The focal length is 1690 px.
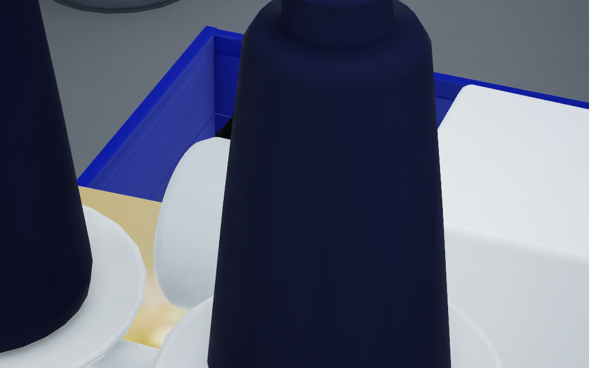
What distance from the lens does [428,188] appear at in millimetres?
396

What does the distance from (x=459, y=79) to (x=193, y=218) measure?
121.3 centimetres

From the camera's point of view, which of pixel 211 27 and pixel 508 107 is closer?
pixel 508 107

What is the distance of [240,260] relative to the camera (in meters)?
0.40

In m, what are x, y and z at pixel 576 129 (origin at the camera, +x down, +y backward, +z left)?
(-0.023, -0.708, -0.119)

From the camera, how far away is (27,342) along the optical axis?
0.46 meters

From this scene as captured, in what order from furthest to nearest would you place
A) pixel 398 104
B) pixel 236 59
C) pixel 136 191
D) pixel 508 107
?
1. pixel 236 59
2. pixel 136 191
3. pixel 508 107
4. pixel 398 104

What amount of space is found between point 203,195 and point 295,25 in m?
0.36

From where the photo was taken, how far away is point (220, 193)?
729 millimetres

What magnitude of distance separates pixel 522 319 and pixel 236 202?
0.29 m

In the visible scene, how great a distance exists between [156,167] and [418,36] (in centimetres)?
153.5

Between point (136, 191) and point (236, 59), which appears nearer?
point (136, 191)

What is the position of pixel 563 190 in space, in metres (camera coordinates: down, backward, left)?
(0.002, -0.672, -0.107)

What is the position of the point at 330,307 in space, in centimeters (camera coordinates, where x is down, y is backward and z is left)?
(2.9, -39.7, -0.8)

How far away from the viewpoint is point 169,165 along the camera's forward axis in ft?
6.37

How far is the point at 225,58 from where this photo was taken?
2.00 meters

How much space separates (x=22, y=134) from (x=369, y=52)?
0.334ft

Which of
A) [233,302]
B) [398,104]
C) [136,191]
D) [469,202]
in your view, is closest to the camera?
[398,104]

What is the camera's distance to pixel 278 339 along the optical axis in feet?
1.33

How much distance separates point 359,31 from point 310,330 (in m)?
0.07

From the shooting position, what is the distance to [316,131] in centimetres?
37.5

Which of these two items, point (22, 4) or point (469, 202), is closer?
point (22, 4)

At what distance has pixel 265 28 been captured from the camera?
38.3cm
